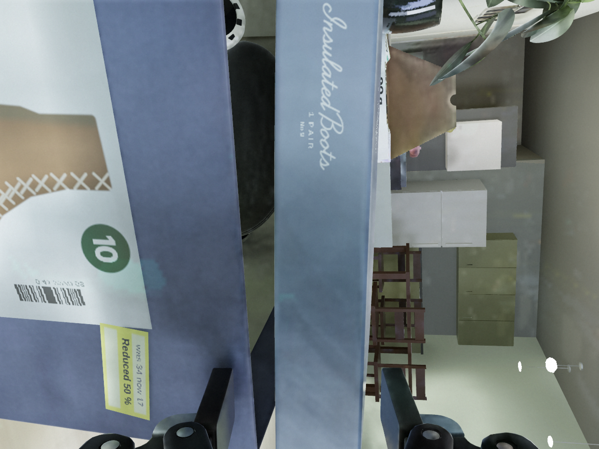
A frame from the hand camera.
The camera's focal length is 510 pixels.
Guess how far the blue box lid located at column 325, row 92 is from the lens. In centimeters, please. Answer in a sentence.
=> The depth of the blue box lid located at column 325, row 92 is 16.2 cm.
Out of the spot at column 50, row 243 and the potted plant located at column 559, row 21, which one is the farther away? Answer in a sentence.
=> Checking the spot at column 50, row 243 against the potted plant located at column 559, row 21, the farther from the camera turns out to be the potted plant located at column 559, row 21.
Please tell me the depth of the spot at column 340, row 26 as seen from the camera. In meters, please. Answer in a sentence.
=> Relative to the camera, the spot at column 340, row 26 sits at a depth of 0.158 m.
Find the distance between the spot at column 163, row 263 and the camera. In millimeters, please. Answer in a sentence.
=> Along the camera's viewing axis, the spot at column 163, row 263 is 178 mm out.
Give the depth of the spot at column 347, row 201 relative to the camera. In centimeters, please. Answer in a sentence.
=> The camera sees the spot at column 347, row 201 at a depth of 16.8 cm.
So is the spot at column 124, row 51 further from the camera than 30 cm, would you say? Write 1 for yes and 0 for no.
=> 0
